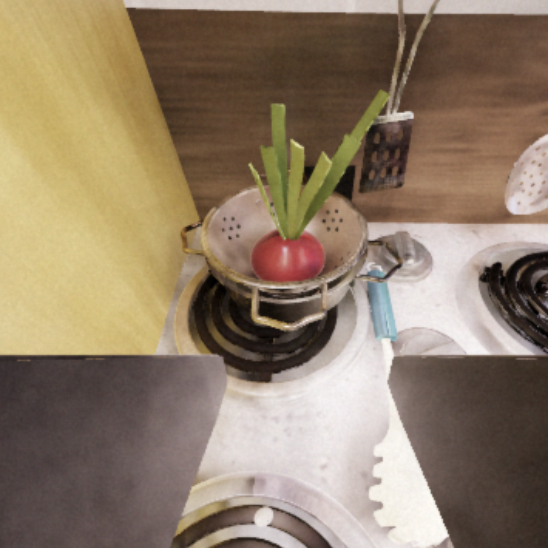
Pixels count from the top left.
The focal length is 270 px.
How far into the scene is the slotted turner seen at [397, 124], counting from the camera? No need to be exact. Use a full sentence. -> The slotted turner seen at [397, 124] lies at roughly 0.16 m from the camera.
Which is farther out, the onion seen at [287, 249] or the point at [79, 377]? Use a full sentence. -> For the onion seen at [287, 249] versus the point at [79, 377], the deeper object is the onion seen at [287, 249].
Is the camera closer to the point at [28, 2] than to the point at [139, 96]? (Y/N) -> Y
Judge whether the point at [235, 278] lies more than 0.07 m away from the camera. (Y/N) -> Y
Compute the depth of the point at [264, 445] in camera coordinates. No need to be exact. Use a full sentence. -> Looking through the camera, the point at [264, 445] is about 0.13 m away.
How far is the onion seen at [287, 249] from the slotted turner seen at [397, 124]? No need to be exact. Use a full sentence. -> The segment joining the onion seen at [287, 249] and the slotted turner seen at [397, 124] has a length of 0.09 m.
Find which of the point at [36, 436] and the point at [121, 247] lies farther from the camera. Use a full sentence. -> Of the two, the point at [36, 436] and the point at [121, 247], the farther is the point at [121, 247].
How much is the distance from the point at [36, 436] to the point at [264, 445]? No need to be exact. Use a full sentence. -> The Euclidean distance from the point at [36, 436] to the point at [264, 445] measures 0.13 m.
